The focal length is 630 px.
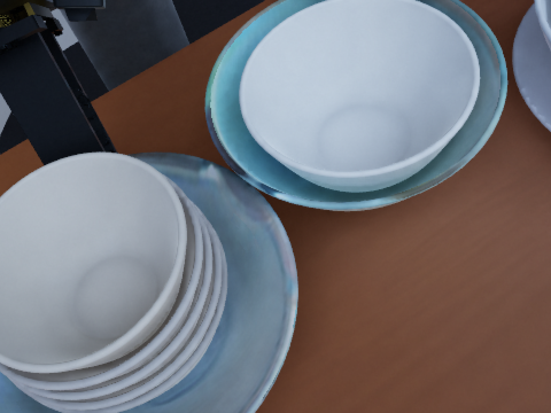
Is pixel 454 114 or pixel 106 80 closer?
pixel 454 114

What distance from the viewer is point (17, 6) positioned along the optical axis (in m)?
0.300

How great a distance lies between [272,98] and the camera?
0.347m

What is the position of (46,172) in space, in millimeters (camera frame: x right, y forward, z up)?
(-101, 273, 15)

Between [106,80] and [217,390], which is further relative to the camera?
[106,80]

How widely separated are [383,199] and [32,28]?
0.170 meters

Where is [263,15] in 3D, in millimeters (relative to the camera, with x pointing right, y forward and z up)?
(-7, 355, 108)

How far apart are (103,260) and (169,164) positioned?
0.064 meters

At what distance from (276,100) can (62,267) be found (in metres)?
0.146

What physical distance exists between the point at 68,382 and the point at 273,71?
0.197 m

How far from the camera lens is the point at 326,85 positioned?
368mm

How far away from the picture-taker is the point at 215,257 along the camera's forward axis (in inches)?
10.66

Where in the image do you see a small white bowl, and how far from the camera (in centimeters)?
[68, 273], 29.2 centimeters

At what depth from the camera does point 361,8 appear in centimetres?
34.5

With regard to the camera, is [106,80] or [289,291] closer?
[289,291]

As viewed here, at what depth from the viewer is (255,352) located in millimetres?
285

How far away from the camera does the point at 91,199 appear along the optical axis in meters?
0.285

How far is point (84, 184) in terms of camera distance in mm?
280
